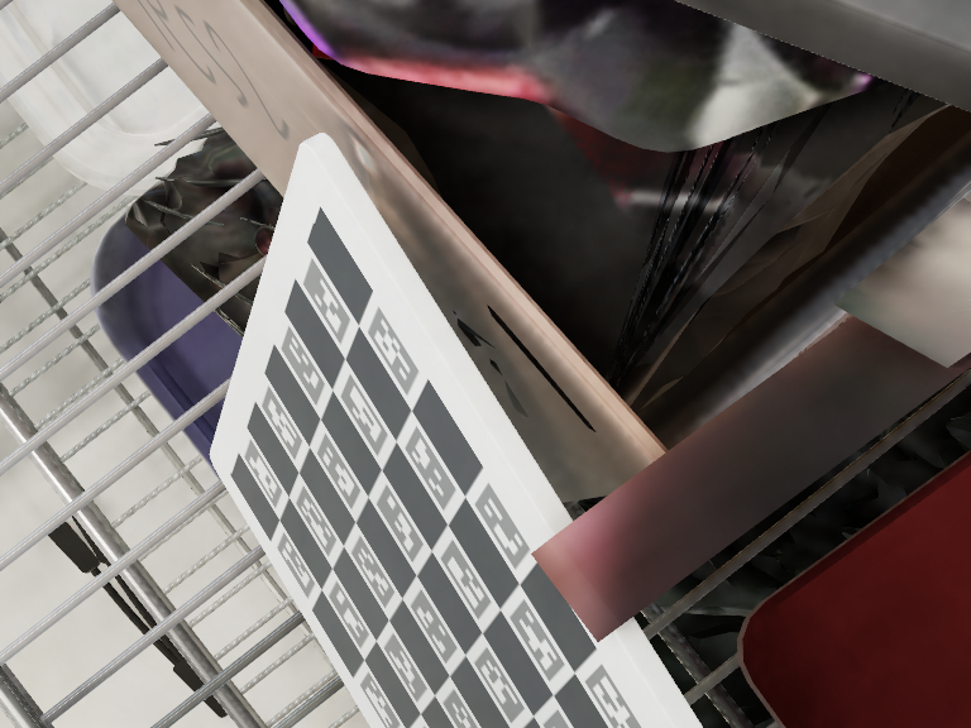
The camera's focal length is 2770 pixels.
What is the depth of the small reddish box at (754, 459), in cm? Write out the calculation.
Physical span ~ 2.0 cm
Edge pixels: (720, 413), (786, 501)
Apparent span = sqrt((786 - 720)**2 + (501 - 413)**2) = 110 px
Distance = focal length * physical span / apparent span = 2770 * 2.0 / 110 = 50.4 cm
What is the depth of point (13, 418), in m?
0.74
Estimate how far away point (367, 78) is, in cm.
57.7
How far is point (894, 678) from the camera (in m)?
0.57
